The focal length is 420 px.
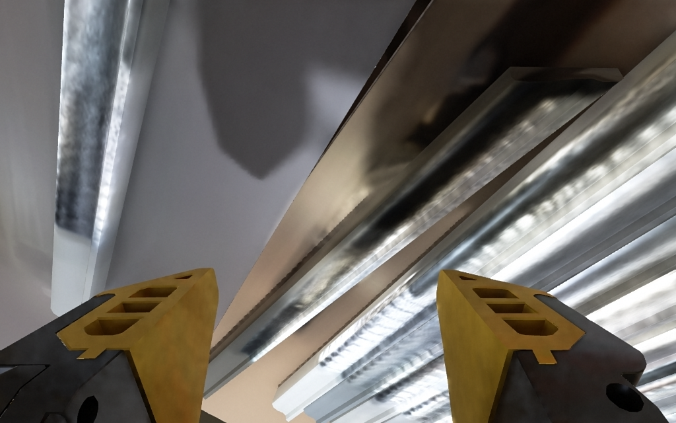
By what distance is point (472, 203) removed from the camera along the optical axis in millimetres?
187

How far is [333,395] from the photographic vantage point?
30.5 centimetres

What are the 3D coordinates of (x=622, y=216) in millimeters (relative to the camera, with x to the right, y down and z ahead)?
(108, 2, 158)

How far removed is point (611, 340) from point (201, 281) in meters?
0.11

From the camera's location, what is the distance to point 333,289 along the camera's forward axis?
0.23 metres

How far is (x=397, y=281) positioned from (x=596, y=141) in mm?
123

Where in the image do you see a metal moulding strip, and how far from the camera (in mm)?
[520,94], 138 mm

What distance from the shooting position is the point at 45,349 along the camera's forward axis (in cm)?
8.5

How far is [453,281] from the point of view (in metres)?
0.13

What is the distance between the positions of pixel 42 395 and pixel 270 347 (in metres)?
0.23

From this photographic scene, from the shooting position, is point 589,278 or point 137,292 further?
point 589,278

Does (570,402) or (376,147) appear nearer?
(570,402)

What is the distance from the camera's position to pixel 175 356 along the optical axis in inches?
4.26

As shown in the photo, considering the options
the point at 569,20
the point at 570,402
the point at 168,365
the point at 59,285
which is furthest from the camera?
the point at 59,285

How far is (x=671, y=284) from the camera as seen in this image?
6.55 inches

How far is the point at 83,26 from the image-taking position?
131 millimetres

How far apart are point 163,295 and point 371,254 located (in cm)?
10.9

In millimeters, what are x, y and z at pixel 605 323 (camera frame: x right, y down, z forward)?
(122, 51, 190)
